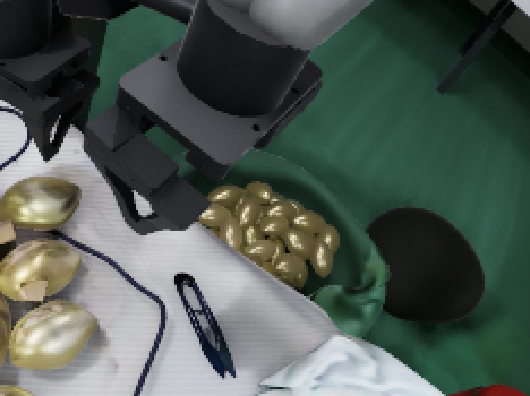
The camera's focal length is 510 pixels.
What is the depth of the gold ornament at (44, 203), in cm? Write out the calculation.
Physical size ≈ 7.4 cm
Endpoints: (2, 196), (76, 209)
Size in pixels = sqrt((76 - 2)^2 + (209 - 196)^2) = 75 px
Distance from the camera = focal length * physical size / size in pixels = 510 * 7.4 / 75 = 50.3 cm
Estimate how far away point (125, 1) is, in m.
0.243
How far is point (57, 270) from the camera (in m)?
0.437
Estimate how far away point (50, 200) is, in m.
0.474
